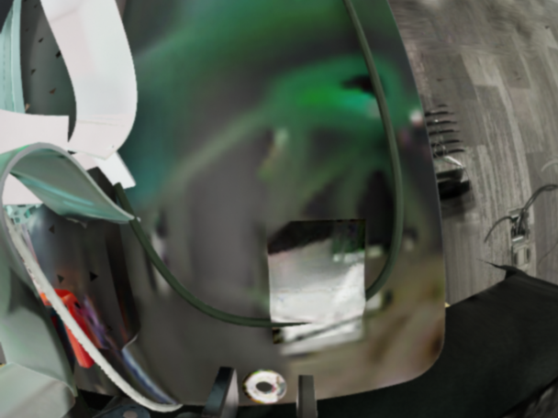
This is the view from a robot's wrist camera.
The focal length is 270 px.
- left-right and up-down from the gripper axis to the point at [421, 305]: right: 0.071 meters and up: 0.036 meters
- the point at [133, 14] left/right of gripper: left
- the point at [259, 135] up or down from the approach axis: up
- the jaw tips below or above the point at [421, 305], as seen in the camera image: below
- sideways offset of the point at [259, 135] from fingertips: left: 0.003 meters
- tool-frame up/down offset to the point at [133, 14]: up: 0.195 meters
